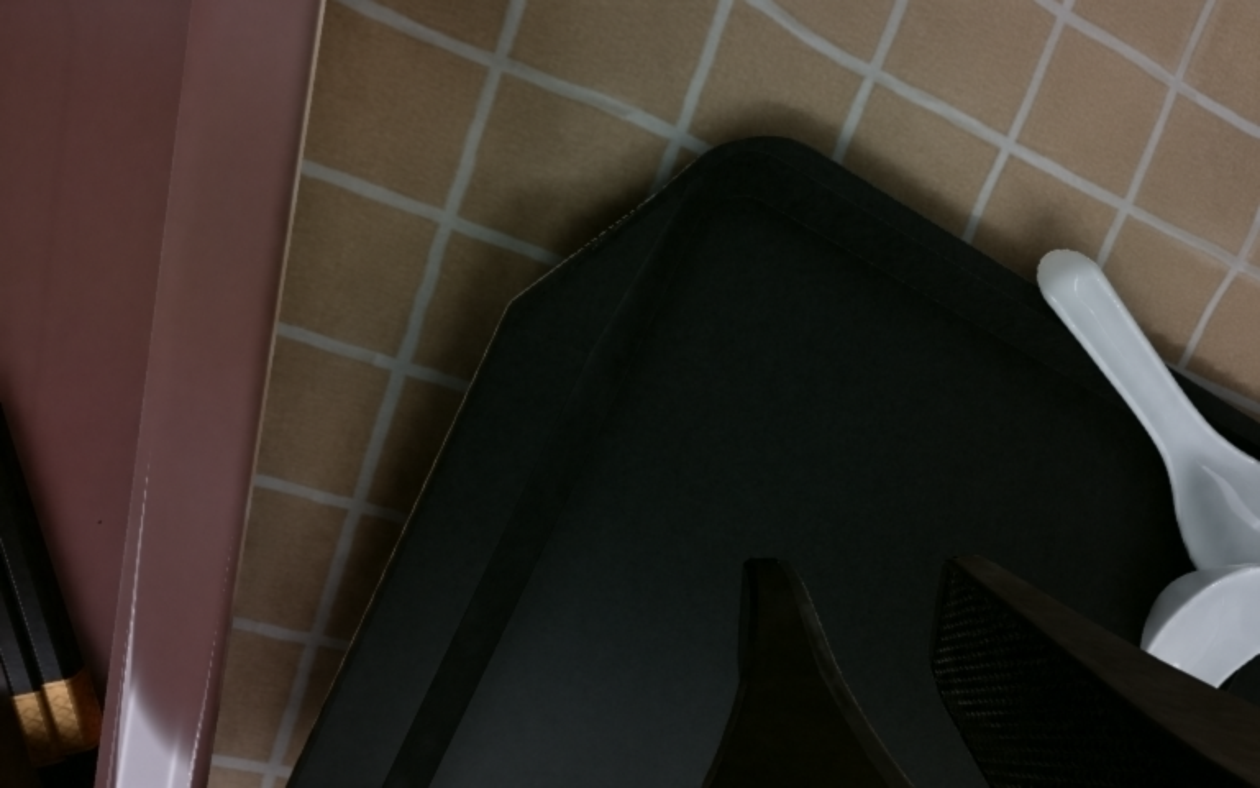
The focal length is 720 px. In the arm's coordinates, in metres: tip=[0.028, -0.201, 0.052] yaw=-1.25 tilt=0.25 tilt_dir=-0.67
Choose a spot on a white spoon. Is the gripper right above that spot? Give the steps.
White spoon: at (1216, 511)
Spot straight below the gripper: (698, 458)
Offset right in the picture ≈ 0.182 m
Offset up in the picture ≈ -0.031 m
Picture right, in the arm's axes = (cos(yaw), sin(yaw)) = (cos(-1.25), sin(-1.25)) = (0.315, -0.949)
Picture up, in the arm's axes = (-sin(yaw), cos(yaw)) = (0.949, 0.315)
Move = offset right · picture right + offset up · picture up = 0.182 · (0.315, -0.949) + (-0.031) · (0.949, 0.315) = (0.028, -0.182) m
Goal = tip + move = (0.028, -0.201) + (0.028, -0.182) = (0.056, -0.383) m
Distance to move = √(0.028² + (-0.182)²) = 0.184 m
Lined up (within 0.02 m)? 0.184 ≥ 0.02, so no
